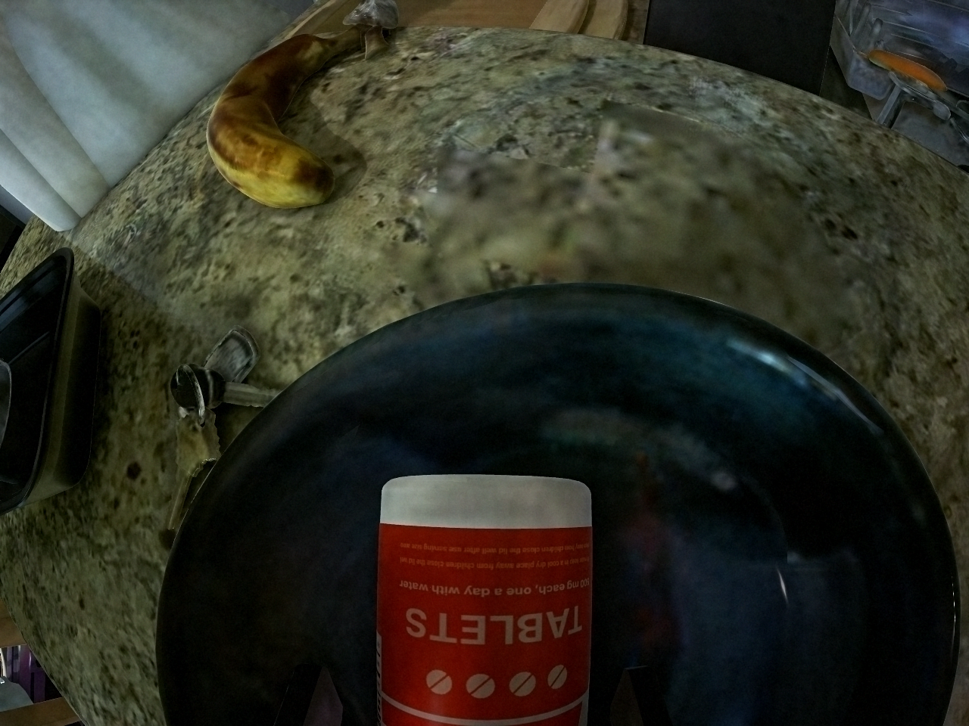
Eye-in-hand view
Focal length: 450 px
### Side offset from my fingertips to the spot at (391, 265)? Use a full sentence.
The left/right displacement of the spot at (391, 265) relative to the tool tip is 1.4 inches to the left.

### Am I, at my fingertips, closer than 20 inches to the spot at (132, 318)? Reply YES or NO.
YES

### How much does the wrist need to advance for the fingertips to be even with the spot at (391, 265)? Use a full sentence.
Only counting the approach direction, the spot at (391, 265) is forward of the fingertip plane by 4.6 inches.

### Please say distance from gripper finger tip until the spot at (468, 221). Use a full sentence.
The Euclidean distance from the gripper fingertips to the spot at (468, 221) is 6.3 inches.

### In the gripper's own frame, what's the up/down move from the current aim to the spot at (391, 265)? Use a full sentence.
To bring the jaws onto the spot at (391, 265) vertically in the wrist view, the gripper should travel 3.4 inches up.

